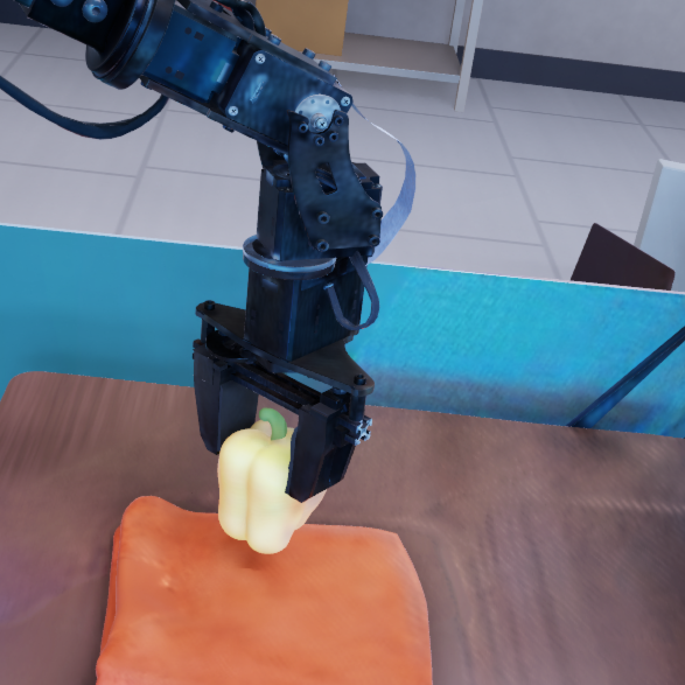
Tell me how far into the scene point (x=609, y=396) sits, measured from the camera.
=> 79.6 centimetres
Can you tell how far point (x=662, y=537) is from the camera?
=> 70.4 centimetres
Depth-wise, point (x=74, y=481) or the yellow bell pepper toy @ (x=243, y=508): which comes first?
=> the yellow bell pepper toy @ (x=243, y=508)
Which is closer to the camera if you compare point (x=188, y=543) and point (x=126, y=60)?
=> point (x=126, y=60)
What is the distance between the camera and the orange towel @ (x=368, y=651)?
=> 57.2 centimetres
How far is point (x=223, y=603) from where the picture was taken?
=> 58.1 centimetres
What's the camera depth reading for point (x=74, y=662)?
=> 55.5 centimetres
